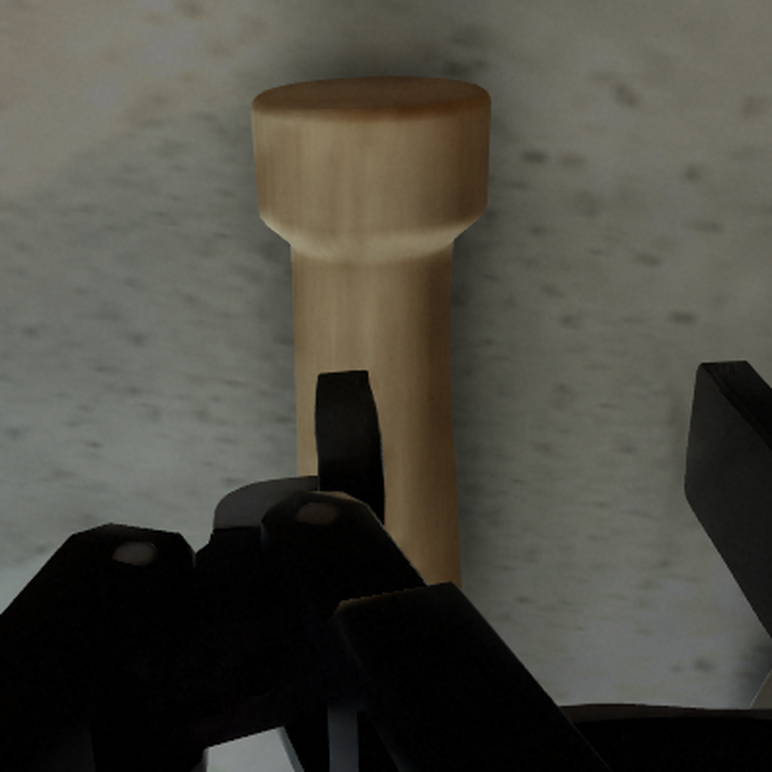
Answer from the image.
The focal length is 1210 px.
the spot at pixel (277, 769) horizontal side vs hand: Left.
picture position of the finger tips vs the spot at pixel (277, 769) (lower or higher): Higher.
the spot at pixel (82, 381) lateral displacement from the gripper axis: 7.6cm to the left.
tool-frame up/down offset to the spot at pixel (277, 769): 12.1cm down.
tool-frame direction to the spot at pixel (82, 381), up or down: Down.
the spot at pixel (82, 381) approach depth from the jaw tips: 7.2cm.
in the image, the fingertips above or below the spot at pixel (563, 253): Below.
